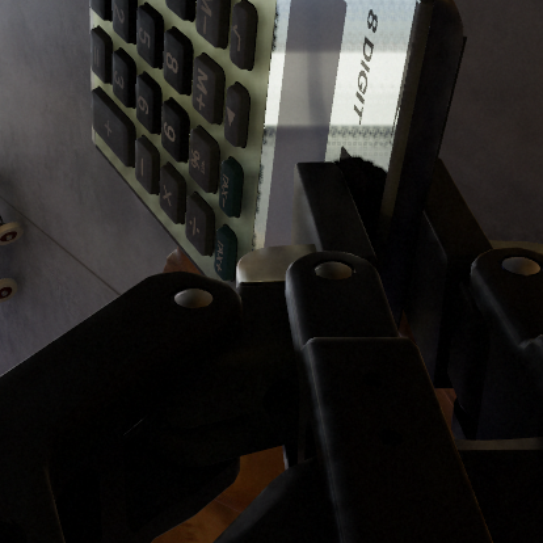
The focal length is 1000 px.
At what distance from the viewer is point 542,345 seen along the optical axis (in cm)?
10.6

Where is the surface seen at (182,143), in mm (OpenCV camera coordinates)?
(-20, -29, 227)

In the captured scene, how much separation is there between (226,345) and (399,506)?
40mm

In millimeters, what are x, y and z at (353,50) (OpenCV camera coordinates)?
(12, -34, 152)

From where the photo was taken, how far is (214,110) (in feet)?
0.68

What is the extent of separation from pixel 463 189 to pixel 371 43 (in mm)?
168

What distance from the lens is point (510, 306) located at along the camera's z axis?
119 millimetres

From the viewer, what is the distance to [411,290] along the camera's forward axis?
0.522 feet

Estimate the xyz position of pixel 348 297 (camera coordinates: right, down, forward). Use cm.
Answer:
(0.9, 0.3, 12.1)

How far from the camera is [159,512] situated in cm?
12.0

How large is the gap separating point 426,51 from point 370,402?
0.06m

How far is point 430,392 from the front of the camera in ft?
0.32

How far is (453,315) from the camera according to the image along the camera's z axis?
0.458 ft

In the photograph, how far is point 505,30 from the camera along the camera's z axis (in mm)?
278

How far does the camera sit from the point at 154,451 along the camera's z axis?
0.424ft
